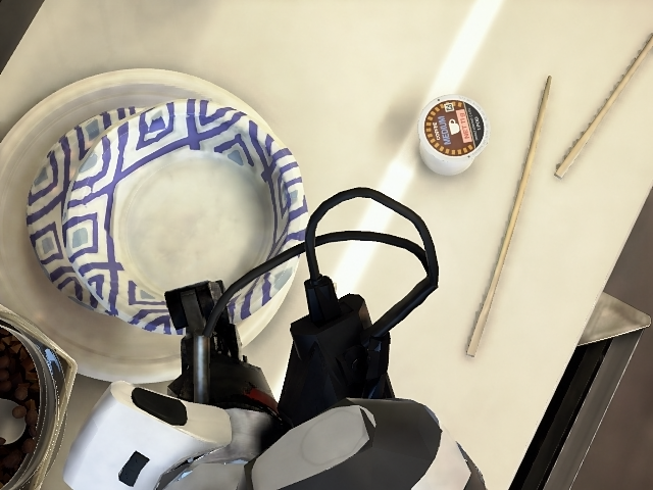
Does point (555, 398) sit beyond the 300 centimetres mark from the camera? no
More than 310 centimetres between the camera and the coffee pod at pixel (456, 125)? no
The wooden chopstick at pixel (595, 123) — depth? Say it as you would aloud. one hundred thirty-eight centimetres
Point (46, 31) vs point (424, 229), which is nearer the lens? point (424, 229)
